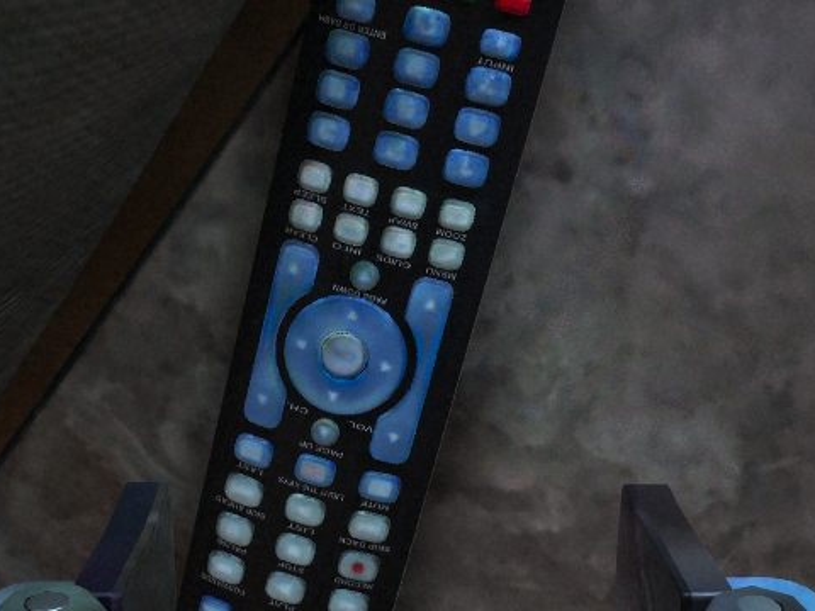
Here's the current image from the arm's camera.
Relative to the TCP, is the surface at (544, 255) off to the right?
yep

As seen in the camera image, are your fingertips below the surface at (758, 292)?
yep

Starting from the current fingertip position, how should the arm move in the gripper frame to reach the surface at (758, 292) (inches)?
3.1 inches to the right, 0.8 inches up and 2.8 inches forward

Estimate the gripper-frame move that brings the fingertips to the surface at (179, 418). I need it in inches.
2.0 inches to the left, 0.7 inches down and 3.6 inches forward

